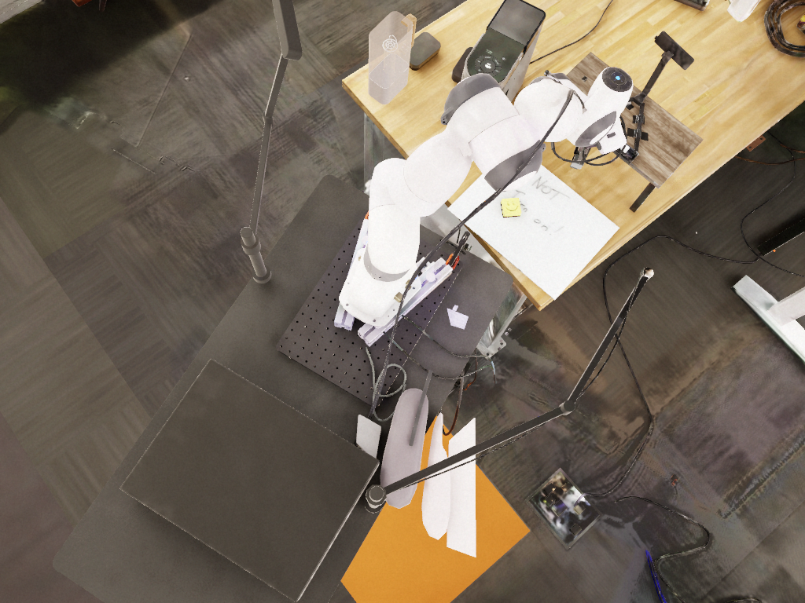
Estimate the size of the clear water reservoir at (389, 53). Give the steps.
True size ≈ 28.1 cm
Edges: (384, 105), (394, 10)
Size in pixels = √((394 − 384)² + (105 − 10)²) = 96 px
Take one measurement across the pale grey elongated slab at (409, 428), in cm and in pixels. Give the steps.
True size ≈ 8.5 cm
Edges: (390, 426), (425, 431)
Size in pixels = √((425 − 390)² + (431 − 426)²) = 35 px
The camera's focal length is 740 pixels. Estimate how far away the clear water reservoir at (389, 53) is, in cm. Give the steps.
Distance = focal length × true size / size in pixels = 740 × 28.1 / 96 = 216.6 cm
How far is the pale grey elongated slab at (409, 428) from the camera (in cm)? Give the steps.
Distance = focal length × true size / size in pixels = 740 × 8.5 / 35 = 179.7 cm
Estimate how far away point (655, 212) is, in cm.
216.0
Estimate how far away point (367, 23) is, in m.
3.195
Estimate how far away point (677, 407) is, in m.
2.740
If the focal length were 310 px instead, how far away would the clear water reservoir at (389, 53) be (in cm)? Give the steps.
Distance = focal length × true size / size in pixels = 310 × 28.1 / 96 = 90.7 cm
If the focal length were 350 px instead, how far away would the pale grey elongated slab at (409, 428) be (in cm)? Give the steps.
Distance = focal length × true size / size in pixels = 350 × 8.5 / 35 = 85.0 cm
